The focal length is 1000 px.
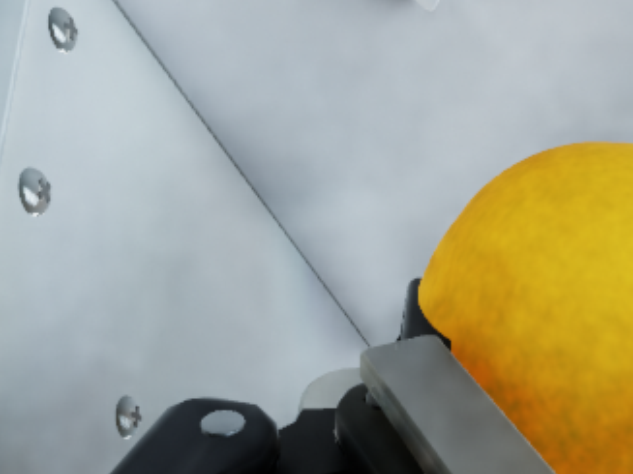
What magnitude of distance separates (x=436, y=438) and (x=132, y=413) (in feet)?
0.345

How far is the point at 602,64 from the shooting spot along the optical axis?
212 mm

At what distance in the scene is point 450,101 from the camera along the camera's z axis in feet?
0.746

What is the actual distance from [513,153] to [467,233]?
116mm

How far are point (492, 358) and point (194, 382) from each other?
4.16 inches

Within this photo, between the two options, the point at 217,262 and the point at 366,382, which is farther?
the point at 217,262

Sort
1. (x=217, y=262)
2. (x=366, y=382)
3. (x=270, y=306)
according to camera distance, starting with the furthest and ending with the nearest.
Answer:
(x=270, y=306) → (x=217, y=262) → (x=366, y=382)

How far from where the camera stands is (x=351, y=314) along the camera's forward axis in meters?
0.348

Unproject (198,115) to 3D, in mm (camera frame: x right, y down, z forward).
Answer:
(-27, -28, 236)

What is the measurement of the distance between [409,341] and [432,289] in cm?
2.2

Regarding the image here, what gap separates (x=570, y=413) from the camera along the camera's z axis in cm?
12.1

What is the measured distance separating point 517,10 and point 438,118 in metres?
0.042

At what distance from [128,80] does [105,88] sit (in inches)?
0.42

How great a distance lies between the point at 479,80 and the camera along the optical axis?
0.219 m

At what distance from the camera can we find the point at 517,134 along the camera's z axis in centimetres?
23.9

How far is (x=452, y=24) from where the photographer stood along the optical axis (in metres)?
0.202

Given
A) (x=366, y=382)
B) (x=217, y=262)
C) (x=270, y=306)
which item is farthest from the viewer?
(x=270, y=306)

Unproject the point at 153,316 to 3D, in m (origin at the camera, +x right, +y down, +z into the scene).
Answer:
(-0.032, 0.016, 0.204)

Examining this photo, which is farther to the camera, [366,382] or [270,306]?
[270,306]

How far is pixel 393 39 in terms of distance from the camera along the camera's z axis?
20.8cm

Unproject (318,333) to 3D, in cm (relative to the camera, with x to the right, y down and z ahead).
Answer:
(0.1, 3.0, 31.4)

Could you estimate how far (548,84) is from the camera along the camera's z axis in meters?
0.219
